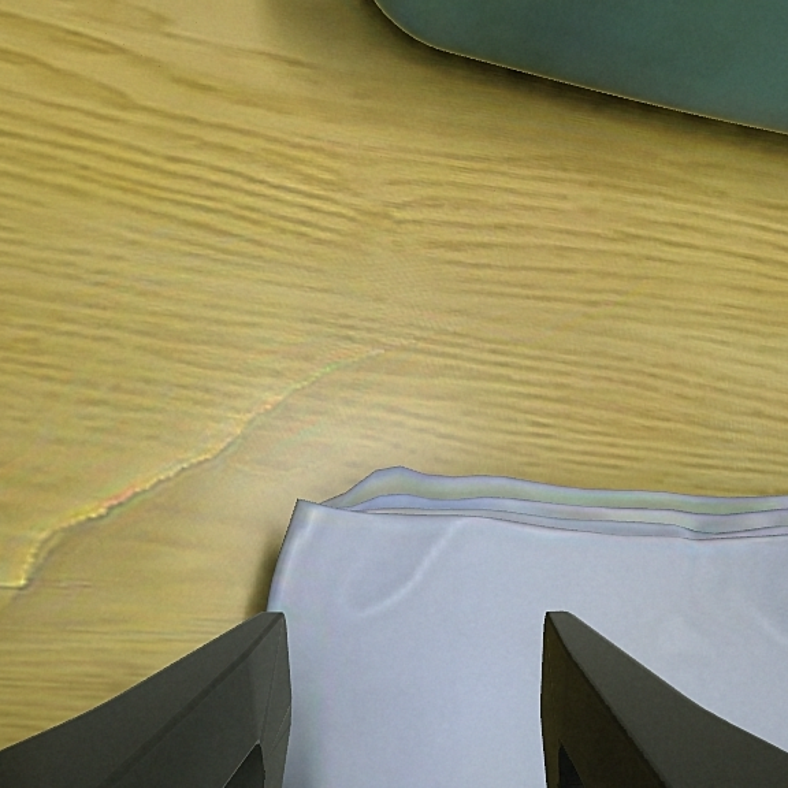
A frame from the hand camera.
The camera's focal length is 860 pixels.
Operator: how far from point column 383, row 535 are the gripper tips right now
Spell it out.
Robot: Ten centimetres.
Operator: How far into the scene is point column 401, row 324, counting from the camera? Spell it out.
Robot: Twenty-five centimetres.
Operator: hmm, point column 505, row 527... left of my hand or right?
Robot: Right.
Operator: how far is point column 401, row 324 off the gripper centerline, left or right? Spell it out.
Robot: Left: one centimetre.
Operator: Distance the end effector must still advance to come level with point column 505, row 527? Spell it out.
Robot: Ten centimetres.
